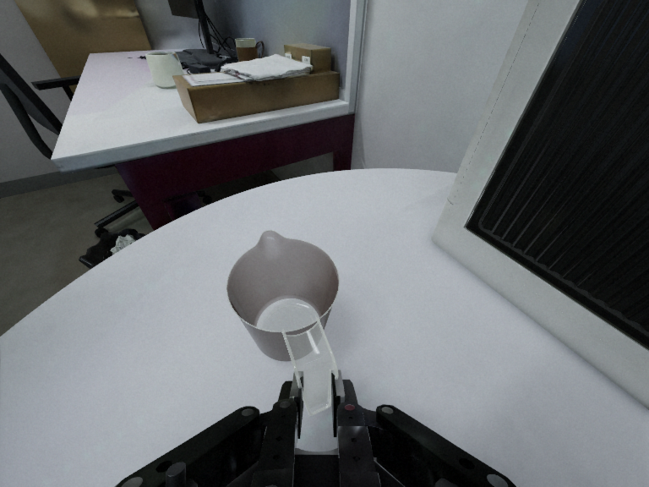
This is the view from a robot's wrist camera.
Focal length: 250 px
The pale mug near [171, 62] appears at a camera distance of 0.860 m.
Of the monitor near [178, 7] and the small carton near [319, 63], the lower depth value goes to the small carton.
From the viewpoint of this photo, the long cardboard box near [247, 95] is 0.672 m away.
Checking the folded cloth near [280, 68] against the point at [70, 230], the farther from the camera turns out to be the point at [70, 230].
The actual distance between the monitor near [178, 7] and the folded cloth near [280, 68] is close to 1.072 m.
